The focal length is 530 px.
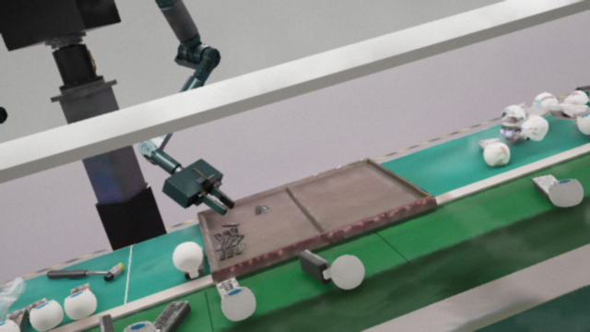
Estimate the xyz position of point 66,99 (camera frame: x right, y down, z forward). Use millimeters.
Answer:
(-685, -201, 1589)

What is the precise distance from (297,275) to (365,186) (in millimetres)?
424

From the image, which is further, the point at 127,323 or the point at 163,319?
the point at 127,323

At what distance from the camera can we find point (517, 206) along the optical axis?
116.9 centimetres

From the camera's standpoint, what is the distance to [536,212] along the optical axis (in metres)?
1.121

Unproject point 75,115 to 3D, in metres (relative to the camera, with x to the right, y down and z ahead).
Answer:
(-0.673, -0.154, 1.619)

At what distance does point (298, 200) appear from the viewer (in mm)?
1443

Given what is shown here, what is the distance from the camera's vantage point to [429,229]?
46.01 inches

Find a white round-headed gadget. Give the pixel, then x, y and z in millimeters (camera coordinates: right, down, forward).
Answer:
(572, 192), at (556, 53, 1059)

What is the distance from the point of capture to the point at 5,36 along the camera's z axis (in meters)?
1.576

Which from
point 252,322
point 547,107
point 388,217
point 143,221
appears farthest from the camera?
point 143,221

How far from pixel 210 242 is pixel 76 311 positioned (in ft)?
1.180

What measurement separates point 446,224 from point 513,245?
17.4cm

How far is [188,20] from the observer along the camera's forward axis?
59.21 inches

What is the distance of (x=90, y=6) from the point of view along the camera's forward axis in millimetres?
1497

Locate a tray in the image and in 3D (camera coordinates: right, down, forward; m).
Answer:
(271, 238), at (-0.057, 0.176, 1.288)

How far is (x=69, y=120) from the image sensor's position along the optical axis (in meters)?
1.633

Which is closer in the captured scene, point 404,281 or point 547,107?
point 404,281

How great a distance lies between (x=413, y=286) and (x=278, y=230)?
43.9 centimetres
